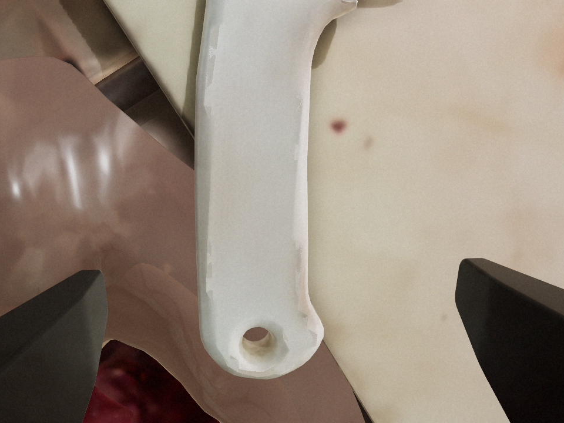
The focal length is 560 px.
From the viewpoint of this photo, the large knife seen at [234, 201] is 15.9 centimetres away.
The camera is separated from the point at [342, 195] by 18.8 centimetres.
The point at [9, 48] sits 17.7 centimetres from the camera.
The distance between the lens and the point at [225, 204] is 15.9 centimetres.
